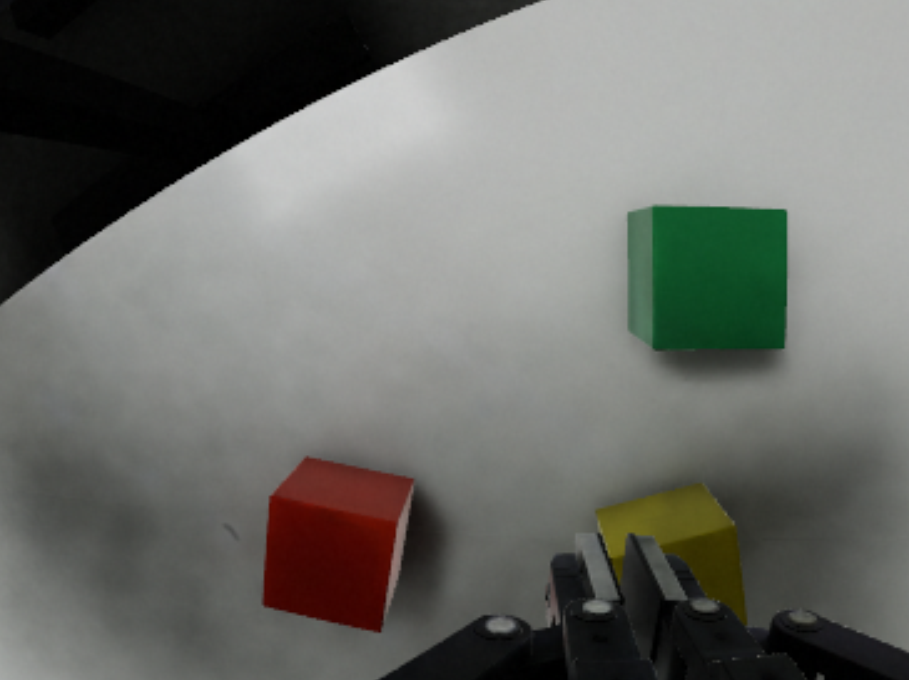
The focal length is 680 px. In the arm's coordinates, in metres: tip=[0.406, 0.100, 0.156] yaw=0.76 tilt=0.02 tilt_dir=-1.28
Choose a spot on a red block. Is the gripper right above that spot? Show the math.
Red block: at (367, 516)
Where the gripper would land: (568, 436)
Offset right in the picture ≈ -0.077 m
Offset up in the picture ≈ -0.020 m
Picture right, in the arm's axes = (cos(yaw), sin(yaw)) = (cos(0.76), sin(0.76)) = (0.725, 0.689)
Picture up, in the arm's axes = (-sin(yaw), cos(yaw)) = (-0.689, 0.725)
Move = offset right * picture right + offset up * picture up = -0.077 * (0.725, 0.689) + (-0.020) * (-0.689, 0.725) = (-0.042, -0.068) m
New position = tip + move = (0.406, 0.100) + (-0.042, -0.068) = (0.364, 0.032) m
Distance to move = sqrt((-0.042)^2 + (-0.068)^2) = 0.080 m
Lined up (within 0.02 m)? 0.080 >= 0.02, so no
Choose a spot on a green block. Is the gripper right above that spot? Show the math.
Green block: at (688, 292)
Where the gripper would land: (568, 436)
Offset right in the picture ≈ 0.033 m
Offset up in the picture ≈ 0.065 m
Picture right, in the arm's axes = (cos(yaw), sin(yaw)) = (cos(0.76), sin(0.76)) = (0.725, 0.689)
Picture up, in the arm's axes = (-sin(yaw), cos(yaw)) = (-0.689, 0.725)
Move = offset right * picture right + offset up * picture up = 0.033 * (0.725, 0.689) + 0.065 * (-0.689, 0.725) = (-0.021, 0.070) m
New position = tip + move = (0.406, 0.100) + (-0.021, 0.070) = (0.385, 0.170) m
Distance to move = sqrt((-0.021)^2 + 0.070^2) = 0.073 m
Lined up (within 0.02 m)? 0.073 >= 0.02, so no
